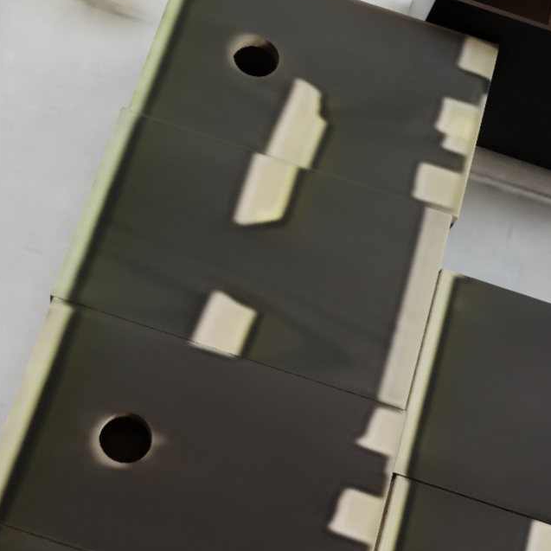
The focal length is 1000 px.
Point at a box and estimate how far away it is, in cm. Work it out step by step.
Location: (247, 32)
Endpoints: (160, 21), (477, 138)
Size in pixels = √((477 - 160)² + (138 - 21)²) = 338 px
Physical size ≈ 21.5 cm
Depth = focal length · physical size / size in pixels = 1000 · 21.5 / 338 = 63.6 cm
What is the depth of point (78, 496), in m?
0.54
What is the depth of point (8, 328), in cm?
68.6
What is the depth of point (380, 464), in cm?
56.5
